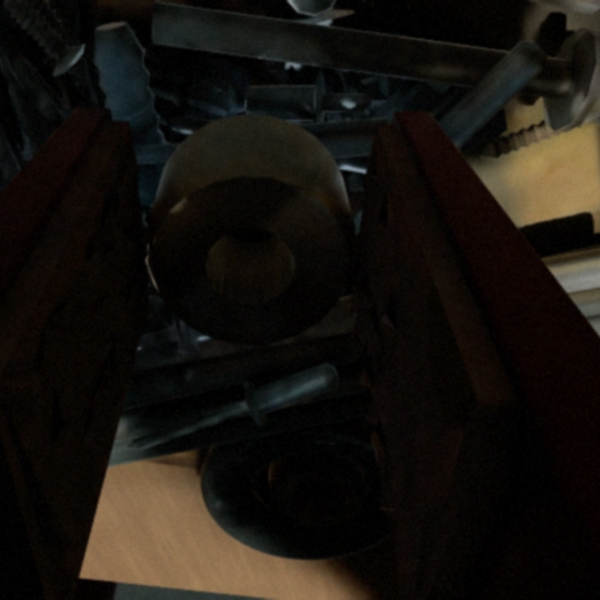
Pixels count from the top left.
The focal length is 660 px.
how much left or right till im lined up with the screw at 25,19
Use inches. Answer: Maybe 1.2 inches left.
Project the fingertip-to-screw at 25,19 vector onto the approach axis: how long is it? Use inches. Answer: 1.3 inches forward.
